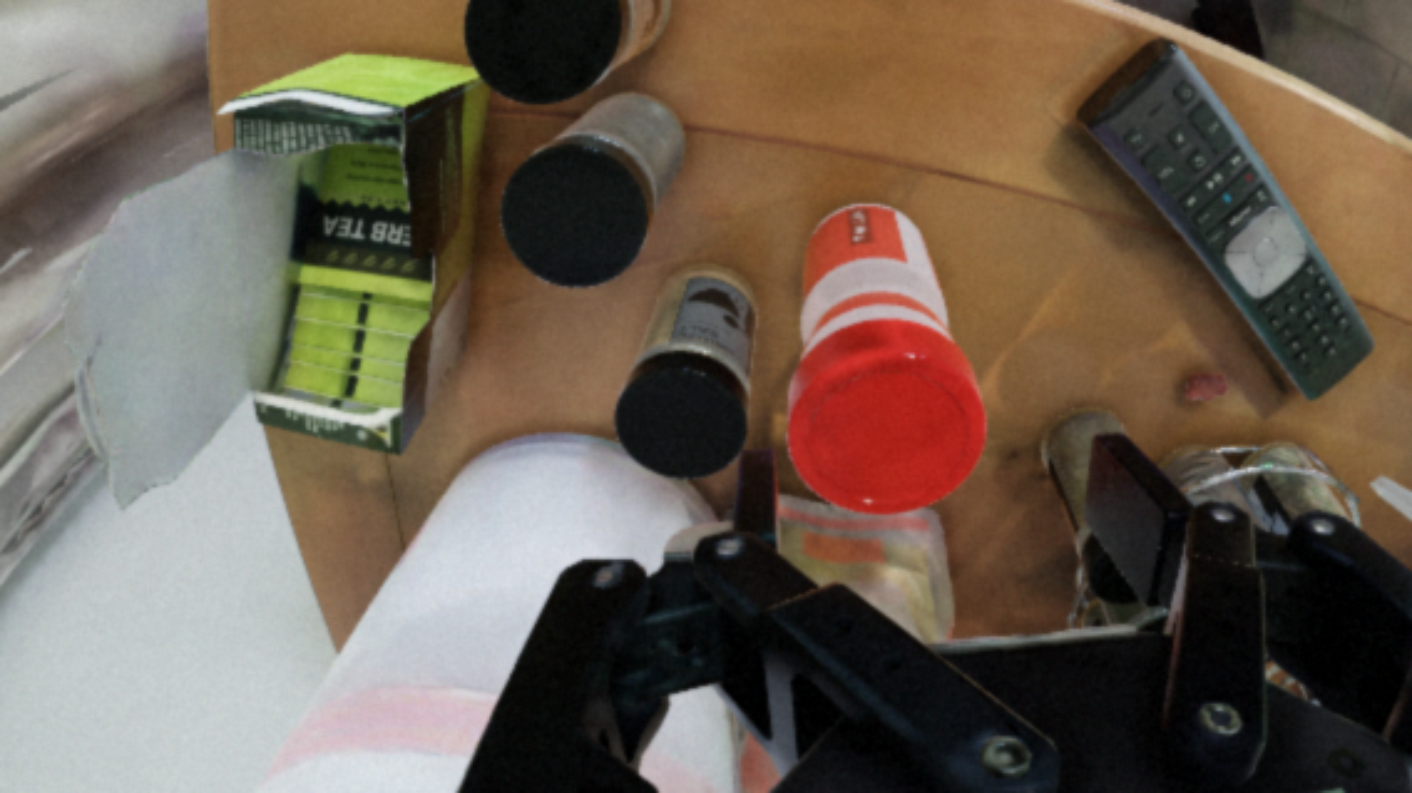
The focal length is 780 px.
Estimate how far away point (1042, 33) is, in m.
0.250
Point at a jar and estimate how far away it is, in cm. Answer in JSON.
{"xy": [712, 297], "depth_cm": 28.5}
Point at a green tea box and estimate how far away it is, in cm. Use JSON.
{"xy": [232, 289], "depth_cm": 21.2}
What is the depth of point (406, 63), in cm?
23.4
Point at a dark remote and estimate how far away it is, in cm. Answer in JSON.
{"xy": [1226, 215], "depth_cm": 26.8}
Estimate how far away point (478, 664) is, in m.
0.234
